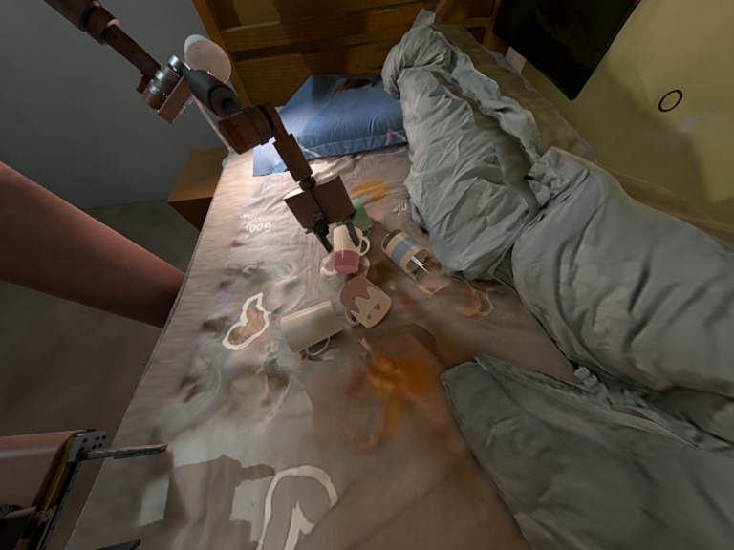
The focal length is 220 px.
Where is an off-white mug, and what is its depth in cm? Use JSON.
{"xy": [305, 335], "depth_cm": 45.3}
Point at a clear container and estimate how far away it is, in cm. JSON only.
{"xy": [398, 244], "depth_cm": 54.3}
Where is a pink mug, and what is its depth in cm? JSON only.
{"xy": [358, 293], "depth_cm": 47.3}
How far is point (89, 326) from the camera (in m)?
1.104
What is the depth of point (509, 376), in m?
0.374
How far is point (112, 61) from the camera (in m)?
0.952
